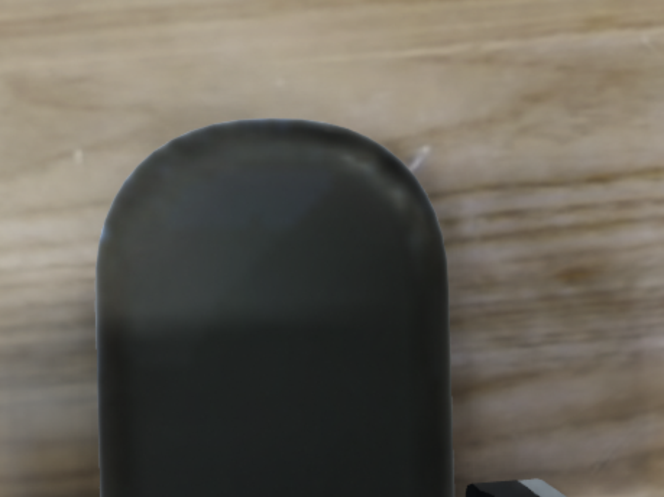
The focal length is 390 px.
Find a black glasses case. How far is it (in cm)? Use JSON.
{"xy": [250, 266], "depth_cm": 6.2}
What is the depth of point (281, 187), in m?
0.062
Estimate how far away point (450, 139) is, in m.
0.098
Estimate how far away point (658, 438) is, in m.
0.100
